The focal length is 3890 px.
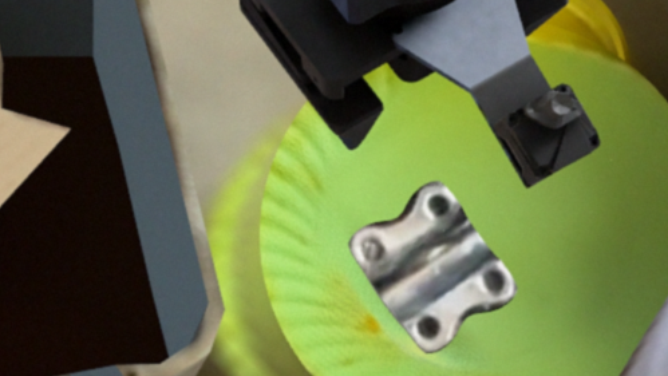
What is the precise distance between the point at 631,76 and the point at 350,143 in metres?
0.132

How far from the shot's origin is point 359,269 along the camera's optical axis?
1491 mm

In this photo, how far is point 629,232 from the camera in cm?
148.8

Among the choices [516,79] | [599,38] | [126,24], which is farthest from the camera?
[599,38]

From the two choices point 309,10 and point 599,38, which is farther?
point 599,38

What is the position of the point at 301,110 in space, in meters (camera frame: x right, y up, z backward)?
(-0.012, 0.030, -1.496)

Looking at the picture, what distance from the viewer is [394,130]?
1.500 m

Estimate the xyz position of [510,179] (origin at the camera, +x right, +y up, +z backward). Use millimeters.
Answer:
(68, 3, -1502)

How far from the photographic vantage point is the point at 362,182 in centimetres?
149.8

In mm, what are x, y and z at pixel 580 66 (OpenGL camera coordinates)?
(95, 47, -1500)

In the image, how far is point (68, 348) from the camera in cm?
148.1

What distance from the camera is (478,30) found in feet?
4.415

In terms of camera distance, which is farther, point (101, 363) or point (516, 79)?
point (101, 363)

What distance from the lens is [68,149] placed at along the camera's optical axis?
4.959 ft

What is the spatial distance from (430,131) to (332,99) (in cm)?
14.0

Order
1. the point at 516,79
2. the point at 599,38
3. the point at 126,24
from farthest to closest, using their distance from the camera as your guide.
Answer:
the point at 599,38, the point at 126,24, the point at 516,79

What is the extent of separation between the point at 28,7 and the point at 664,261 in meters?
0.262

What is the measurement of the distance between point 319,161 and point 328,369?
83 mm

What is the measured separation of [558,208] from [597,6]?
89 mm

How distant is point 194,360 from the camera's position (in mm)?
1347

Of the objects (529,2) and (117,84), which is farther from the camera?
(117,84)

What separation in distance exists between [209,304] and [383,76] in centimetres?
18.0

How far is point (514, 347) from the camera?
1.485m
